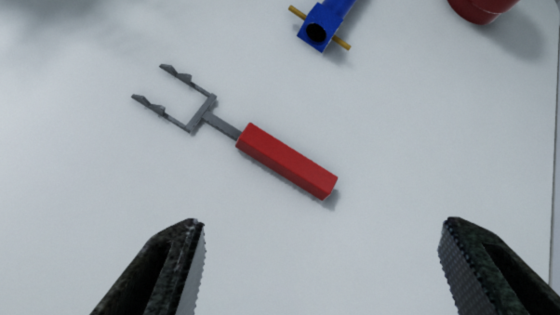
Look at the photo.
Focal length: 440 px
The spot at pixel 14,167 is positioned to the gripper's left.
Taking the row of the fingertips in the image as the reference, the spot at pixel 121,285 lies below it.
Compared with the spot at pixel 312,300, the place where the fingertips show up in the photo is higher.
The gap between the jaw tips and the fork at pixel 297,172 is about 22.7 centimeters.
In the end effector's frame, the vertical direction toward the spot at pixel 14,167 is down.
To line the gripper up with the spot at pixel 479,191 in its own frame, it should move 15.7 centimeters to the right and 16.5 centimeters down.
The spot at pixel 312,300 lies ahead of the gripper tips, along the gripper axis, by 13.8 centimeters.
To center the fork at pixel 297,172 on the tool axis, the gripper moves 0.6 centimeters to the left and 11.2 centimeters down.
